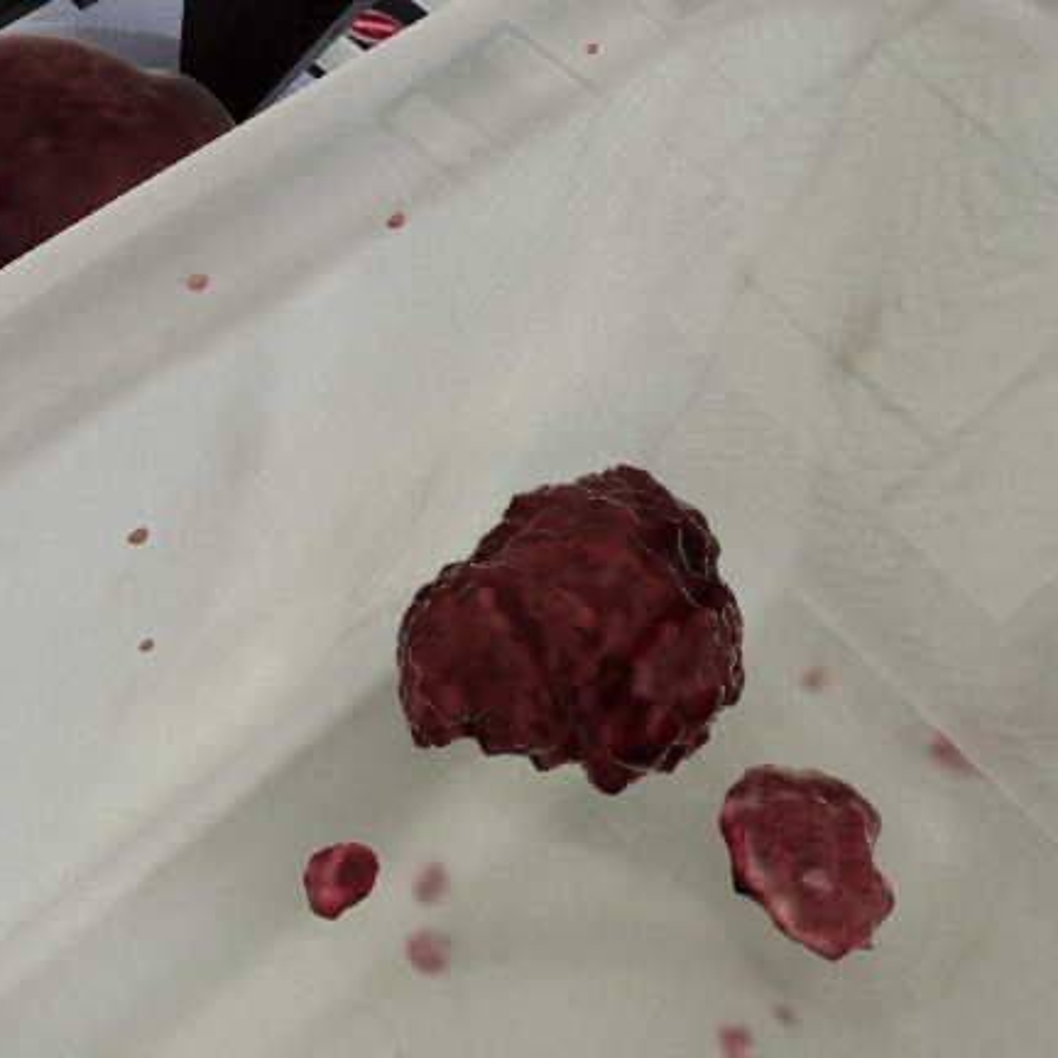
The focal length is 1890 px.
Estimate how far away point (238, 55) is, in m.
0.344
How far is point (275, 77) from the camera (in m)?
0.340
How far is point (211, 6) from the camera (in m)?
0.343
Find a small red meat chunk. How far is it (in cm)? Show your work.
Location: (780, 853)
Edges: (787, 764), (831, 962)
Span in pixels = √((831 - 787)² + (962 - 764)²) = 203 px
Actual span ≈ 3.8 cm
Depth = focal length × actual span / span in pixels = 1890 × 3.8 / 203 = 35.4 cm
